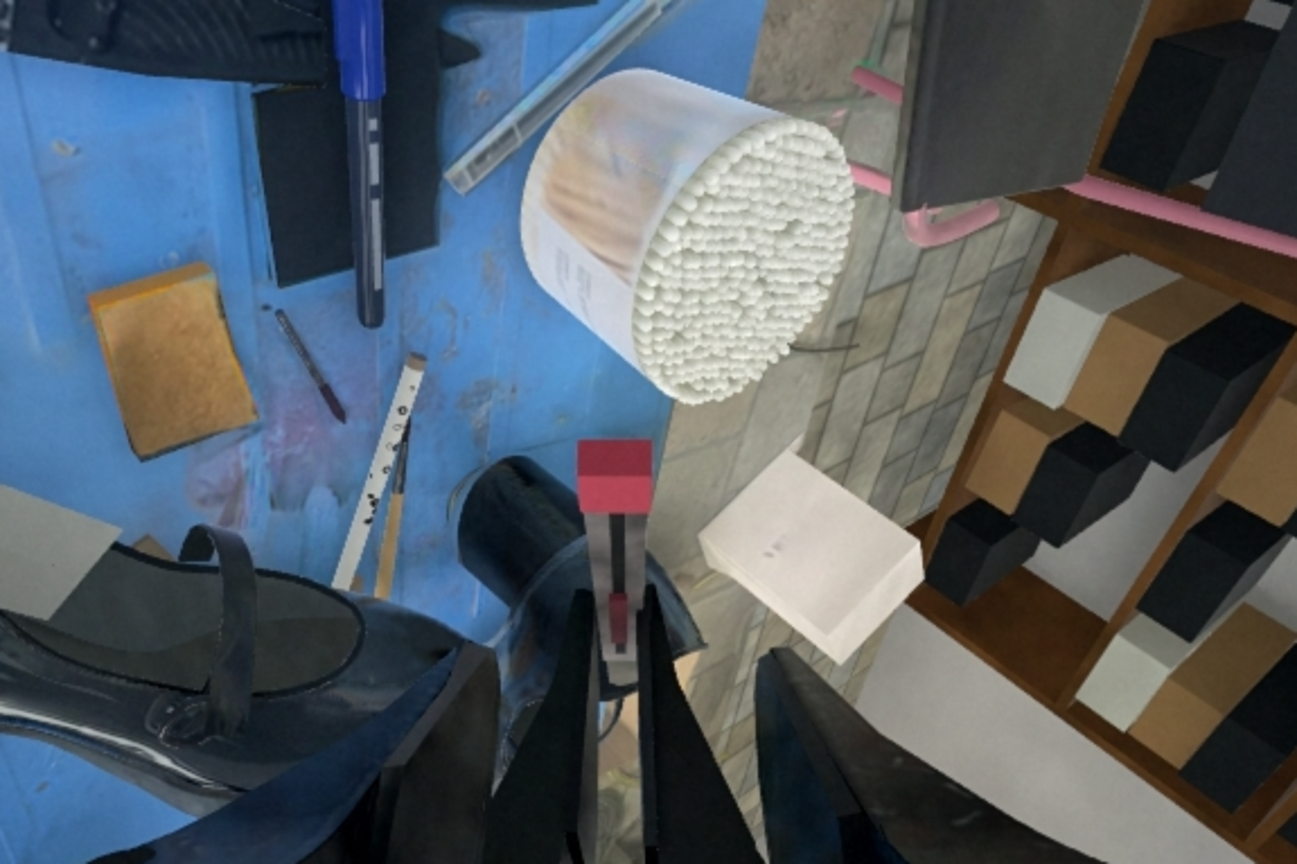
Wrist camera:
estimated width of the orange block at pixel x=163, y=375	37 mm
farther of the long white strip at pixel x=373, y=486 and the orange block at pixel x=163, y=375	The long white strip
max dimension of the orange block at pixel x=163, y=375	54 mm
